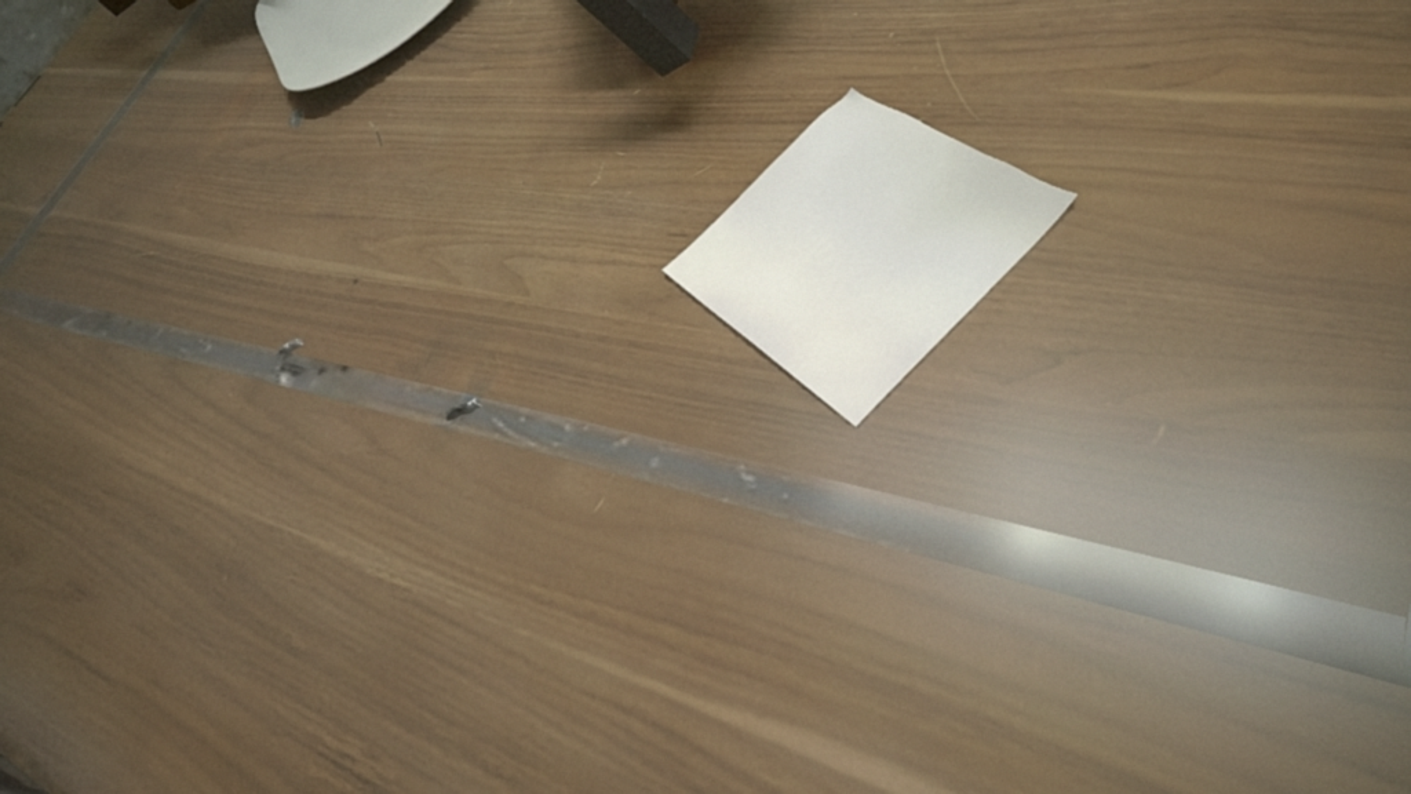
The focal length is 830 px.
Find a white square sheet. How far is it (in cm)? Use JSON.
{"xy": [860, 214], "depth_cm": 44.0}
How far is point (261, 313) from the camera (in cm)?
58.8
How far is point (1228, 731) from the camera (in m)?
0.286
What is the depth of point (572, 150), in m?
0.549
